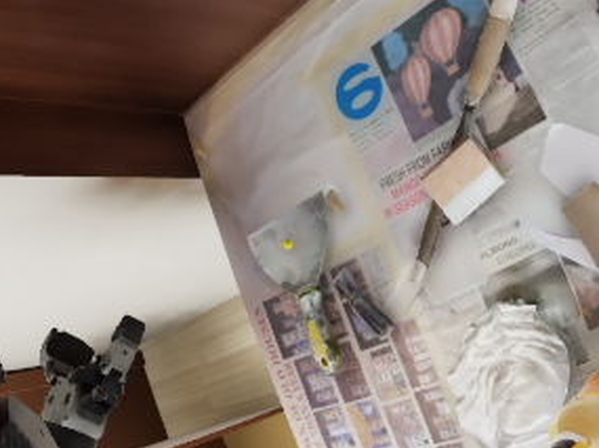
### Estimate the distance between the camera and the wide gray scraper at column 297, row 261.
746 millimetres.

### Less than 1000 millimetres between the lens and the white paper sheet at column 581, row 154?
Yes.

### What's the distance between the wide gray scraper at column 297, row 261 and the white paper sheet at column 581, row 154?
376 millimetres.

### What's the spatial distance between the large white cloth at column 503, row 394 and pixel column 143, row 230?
690 millimetres.

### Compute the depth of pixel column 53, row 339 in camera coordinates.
565 millimetres.

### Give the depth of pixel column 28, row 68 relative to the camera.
641 millimetres.

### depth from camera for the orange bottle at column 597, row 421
402 millimetres.

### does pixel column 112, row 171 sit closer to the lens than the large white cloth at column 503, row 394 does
No.

